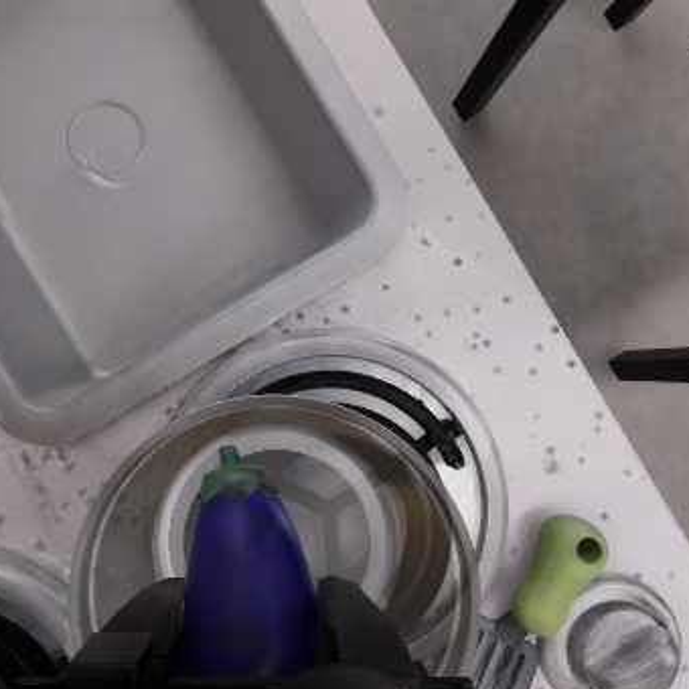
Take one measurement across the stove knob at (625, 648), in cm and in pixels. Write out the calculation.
Actual span ≈ 3.6 cm
Edge pixels: (588, 686), (657, 618)
Span in the image = √((657 - 588)² + (686 - 618)²) = 97 px
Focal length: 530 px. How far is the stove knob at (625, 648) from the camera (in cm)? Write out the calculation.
Distance from the camera = focal length × actual span / span in the image = 530 × 3.6 / 97 = 19.7 cm
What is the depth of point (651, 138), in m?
0.81
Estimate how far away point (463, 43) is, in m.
0.82
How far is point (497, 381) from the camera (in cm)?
20.9
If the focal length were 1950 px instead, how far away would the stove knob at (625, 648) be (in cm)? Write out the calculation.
Distance from the camera = focal length × actual span / span in the image = 1950 × 3.6 / 97 = 72.4 cm
